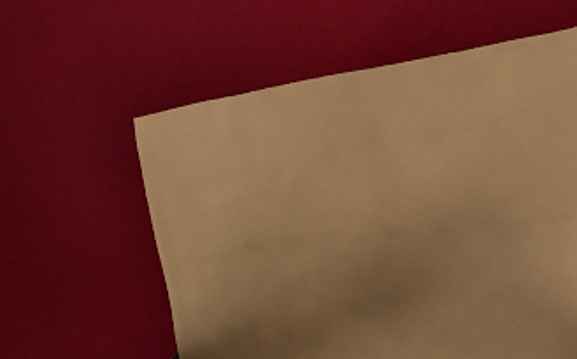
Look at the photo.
the spot at (197, 293) camera distance: 10.2 cm
farthest of the spot at (318, 140) and the spot at (62, 254): the spot at (62, 254)
camera range to the spot at (167, 253): 9.9 cm
distance between the spot at (60, 69) and the spot at (62, 254): 3.8 cm
